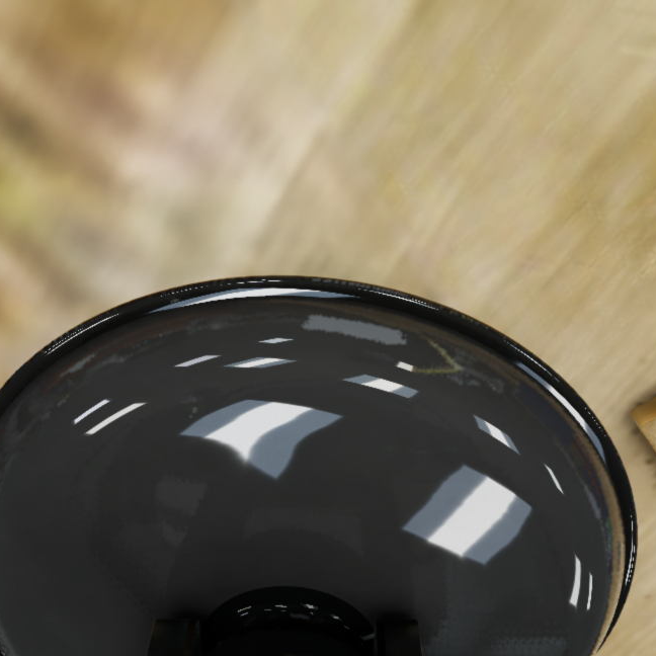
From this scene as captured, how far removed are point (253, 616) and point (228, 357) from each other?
4.3 cm

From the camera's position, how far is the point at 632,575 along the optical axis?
5.24 inches

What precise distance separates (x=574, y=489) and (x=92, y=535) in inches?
2.88

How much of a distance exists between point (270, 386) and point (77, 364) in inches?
1.17

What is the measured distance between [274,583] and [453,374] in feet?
0.14

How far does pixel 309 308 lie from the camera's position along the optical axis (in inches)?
4.12

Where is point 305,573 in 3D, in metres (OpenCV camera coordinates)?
(-0.003, 0.038, 0.115)

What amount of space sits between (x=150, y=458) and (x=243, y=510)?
1.6 centimetres

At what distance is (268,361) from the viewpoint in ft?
0.34

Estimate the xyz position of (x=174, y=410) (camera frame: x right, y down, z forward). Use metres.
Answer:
(-0.021, 0.011, 0.104)

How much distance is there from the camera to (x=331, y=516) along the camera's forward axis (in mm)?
110

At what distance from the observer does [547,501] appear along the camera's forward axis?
0.364 ft

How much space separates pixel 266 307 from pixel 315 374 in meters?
0.01

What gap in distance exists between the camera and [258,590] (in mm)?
117

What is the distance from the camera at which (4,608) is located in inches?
4.89

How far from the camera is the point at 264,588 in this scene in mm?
116

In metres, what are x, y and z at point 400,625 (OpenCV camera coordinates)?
(0.011, 0.045, 0.115)

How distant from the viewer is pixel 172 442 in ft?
0.35
